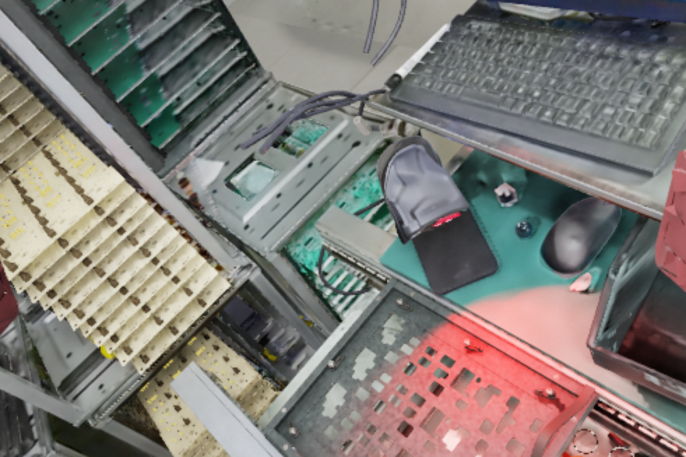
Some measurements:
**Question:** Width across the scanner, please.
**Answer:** That'd be about 2.8 inches.

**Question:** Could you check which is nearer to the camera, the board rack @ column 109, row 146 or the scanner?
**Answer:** Going with the scanner.

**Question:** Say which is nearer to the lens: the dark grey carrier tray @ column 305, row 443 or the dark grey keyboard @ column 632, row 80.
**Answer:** That's the dark grey keyboard.

